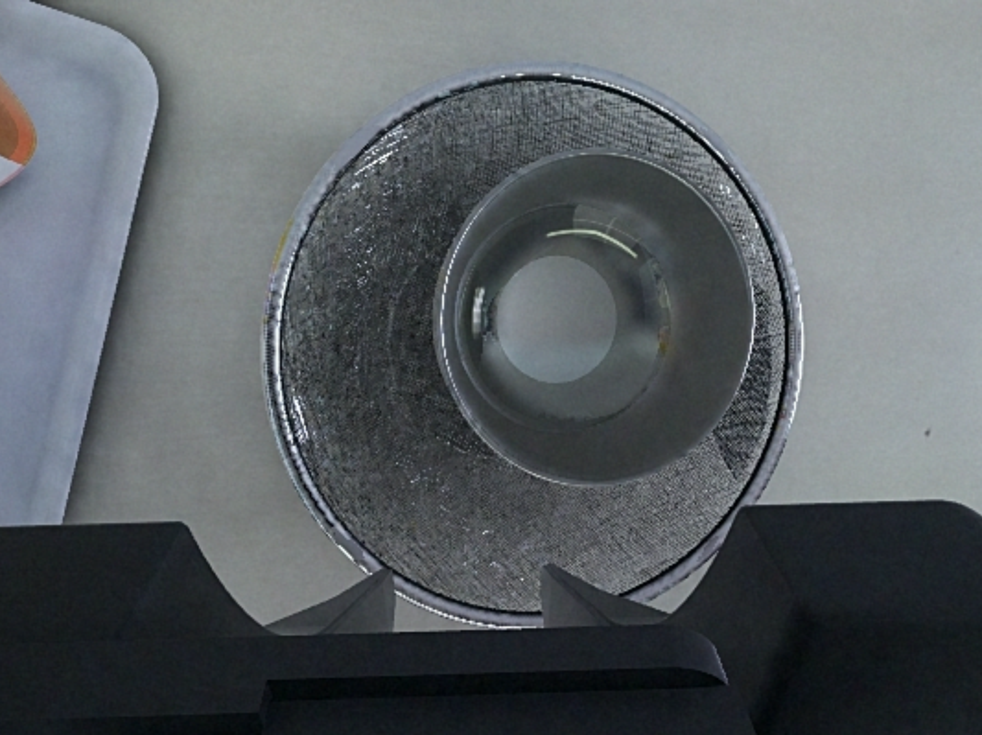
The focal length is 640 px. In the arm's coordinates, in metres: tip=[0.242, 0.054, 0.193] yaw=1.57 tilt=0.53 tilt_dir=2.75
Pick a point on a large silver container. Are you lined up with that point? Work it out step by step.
Large silver container: at (280, 411)
Spot straight below the gripper: (397, 455)
Error right in the picture ≈ -0.048 m
Error up in the picture ≈ 0.033 m
Picture right, in the arm's axes = (cos(yaw), sin(yaw)) = (cos(1.57), sin(1.57)) = (0.001, 1.000)
Picture up, in the arm's axes = (-sin(yaw), cos(yaw)) = (-1.000, 0.001)
Move = error right · picture right + error up · picture up = -0.048 · (0.001, 1.000) + 0.033 · (-1.000, 0.001) = (-0.033, -0.048) m
Goal = tip + move = (0.242, 0.054) + (-0.033, -0.048) = (0.209, 0.006) m
Distance to move = √((-0.033)² + (-0.048)²) = 0.058 m
Lined up (within 0.02 m)? 0.058 ≥ 0.02, so no
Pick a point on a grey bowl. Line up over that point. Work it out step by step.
Grey bowl: at (535, 328)
Spot straight below the gripper: (397, 455)
Error right in the picture ≈ 0.061 m
Error up in the picture ≈ 0.057 m
Picture right, in the arm's axes = (cos(yaw), sin(yaw)) = (cos(1.57), sin(1.57)) = (0.001, 1.000)
Picture up, in the arm's axes = (-sin(yaw), cos(yaw)) = (-1.000, 0.001)
Move = error right · picture right + error up · picture up = 0.061 · (0.001, 1.000) + 0.057 · (-1.000, 0.001) = (-0.057, 0.061) m
Goal = tip + move = (0.242, 0.054) + (-0.057, 0.061) = (0.185, 0.115) m
Distance to move = √((-0.057)² + 0.061²) = 0.083 m
Lined up before moving (within 0.02 m)? 0.083 ≥ 0.02, so no
